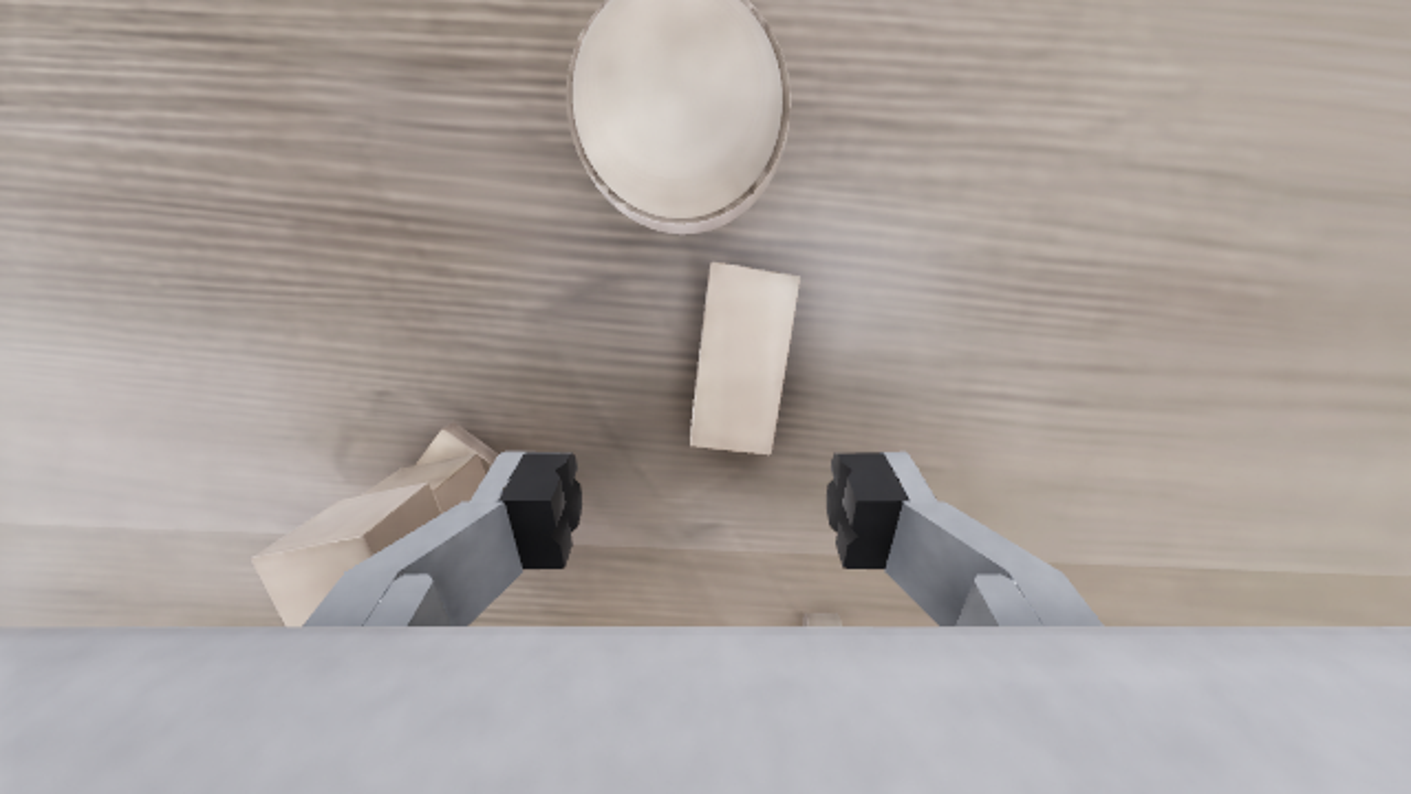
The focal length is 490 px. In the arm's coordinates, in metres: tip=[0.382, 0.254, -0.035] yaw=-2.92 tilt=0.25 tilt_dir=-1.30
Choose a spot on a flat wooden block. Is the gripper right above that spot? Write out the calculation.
Flat wooden block: pixel (741, 329)
Spot straight below the gripper: (707, 400)
Gap right in the picture ≈ 0.012 m
Gap up in the picture ≈ 0.024 m
Picture right, in the arm's axes = (cos(yaw), sin(yaw)) = (cos(-2.92), sin(-2.92)) = (-0.976, -0.220)
Picture up, in the arm's axes = (-sin(yaw), cos(yaw)) = (0.220, -0.976)
Move = gap right × picture right + gap up × picture up = 0.012 × (-0.976, -0.220) + 0.024 × (0.220, -0.976) = (-0.006, -0.026) m
New position = tip + move = (0.382, 0.254) + (-0.006, -0.026) = (0.376, 0.228) m
Length of the move = √((-0.006)² + (-0.026)²) = 0.027 m
Lined up (within 0.02 m)? 0.027 ≥ 0.02, so no
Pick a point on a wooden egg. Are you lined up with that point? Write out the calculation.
Wooden egg: pixel (660, 144)
Spot straight below the gripper: (707, 400)
Gap right in the picture ≈ -0.007 m
Gap up in the picture ≈ 0.065 m
Picture right, in the arm's axes = (cos(yaw), sin(yaw)) = (cos(-2.92), sin(-2.92)) = (-0.976, -0.220)
Picture up, in the arm's axes = (-sin(yaw), cos(yaw)) = (0.220, -0.976)
Move = gap right × picture right + gap up × picture up = -0.007 × (-0.976, -0.220) + 0.065 × (0.220, -0.976) = (0.021, -0.062) m
New position = tip + move = (0.382, 0.254) + (0.021, -0.062) = (0.403, 0.192) m
Length of the move = √(0.021² + (-0.062)²) = 0.065 m
Lined up (within 0.02 m)? 0.065 ≥ 0.02, so no
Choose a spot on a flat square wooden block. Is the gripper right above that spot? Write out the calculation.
Flat square wooden block: pixel (450, 448)
Spot straight below the gripper: (707, 400)
Gap right in the picture ≈ -0.093 m
Gap up in the picture ≈ -0.020 m
Picture right, in the arm's axes = (cos(yaw), sin(yaw)) = (cos(-2.92), sin(-2.92)) = (-0.976, -0.220)
Picture up, in the arm's axes = (-sin(yaw), cos(yaw)) = (0.220, -0.976)
Move = gap right × picture right + gap up × picture up = -0.093 × (-0.976, -0.220) + (-0.020) × (0.220, -0.976) = (0.086, 0.040) m
New position = tip + move = (0.382, 0.254) + (0.086, 0.040) = (0.468, 0.294) m
Length of the move = √(0.086² + 0.040²) = 0.095 m
Lined up (within 0.02 m)? 0.095 ≥ 0.02, so no
